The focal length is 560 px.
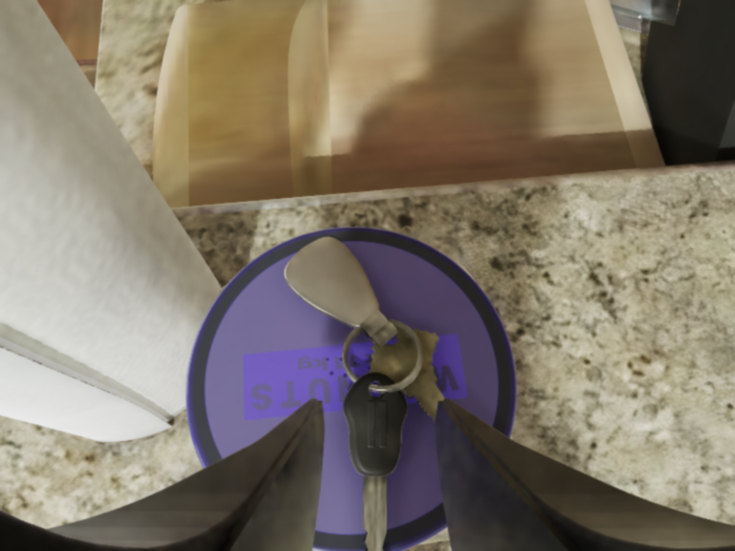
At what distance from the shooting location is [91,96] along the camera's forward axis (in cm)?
18.9

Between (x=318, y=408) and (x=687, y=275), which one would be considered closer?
(x=318, y=408)

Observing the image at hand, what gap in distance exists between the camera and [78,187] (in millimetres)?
178

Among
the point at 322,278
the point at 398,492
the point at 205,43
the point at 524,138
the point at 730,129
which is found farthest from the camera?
the point at 205,43

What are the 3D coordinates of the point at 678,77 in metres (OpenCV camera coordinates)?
(0.292, -0.186, 0.523)

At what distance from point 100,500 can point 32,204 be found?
9.55 inches

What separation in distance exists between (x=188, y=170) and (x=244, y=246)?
0.571ft

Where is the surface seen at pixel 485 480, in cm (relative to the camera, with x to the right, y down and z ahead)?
(1.7, 2.9, 7.9)

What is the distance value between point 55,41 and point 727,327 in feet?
1.35

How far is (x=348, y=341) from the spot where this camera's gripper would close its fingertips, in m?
0.07

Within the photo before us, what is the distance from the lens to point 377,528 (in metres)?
0.17

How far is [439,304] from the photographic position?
7.84 inches

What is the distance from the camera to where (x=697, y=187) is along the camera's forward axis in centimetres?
41.6

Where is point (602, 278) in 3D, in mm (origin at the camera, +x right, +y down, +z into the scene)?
(164, 2, 389)

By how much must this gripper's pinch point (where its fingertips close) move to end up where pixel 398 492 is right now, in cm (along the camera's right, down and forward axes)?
(0.7, 3.8, 5.0)

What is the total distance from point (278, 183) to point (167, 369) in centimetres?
26.4

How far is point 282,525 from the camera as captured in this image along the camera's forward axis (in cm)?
7.6

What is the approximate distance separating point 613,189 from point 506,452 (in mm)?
384

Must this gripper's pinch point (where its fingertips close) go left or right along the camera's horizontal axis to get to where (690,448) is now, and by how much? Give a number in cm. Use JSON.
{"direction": "right", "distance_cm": 19.9}

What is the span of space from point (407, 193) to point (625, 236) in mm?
160

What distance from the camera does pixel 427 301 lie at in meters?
0.20

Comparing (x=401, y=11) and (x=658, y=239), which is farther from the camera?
(x=401, y=11)

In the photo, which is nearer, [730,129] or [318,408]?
[318,408]

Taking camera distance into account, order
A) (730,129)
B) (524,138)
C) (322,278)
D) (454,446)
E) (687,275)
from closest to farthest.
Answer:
(454,446)
(322,278)
(687,275)
(730,129)
(524,138)

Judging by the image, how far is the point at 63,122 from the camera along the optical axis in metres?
0.17

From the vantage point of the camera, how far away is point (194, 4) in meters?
0.60

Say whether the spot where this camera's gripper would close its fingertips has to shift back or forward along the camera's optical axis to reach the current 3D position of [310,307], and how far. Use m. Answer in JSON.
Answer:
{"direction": "forward", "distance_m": 0.073}
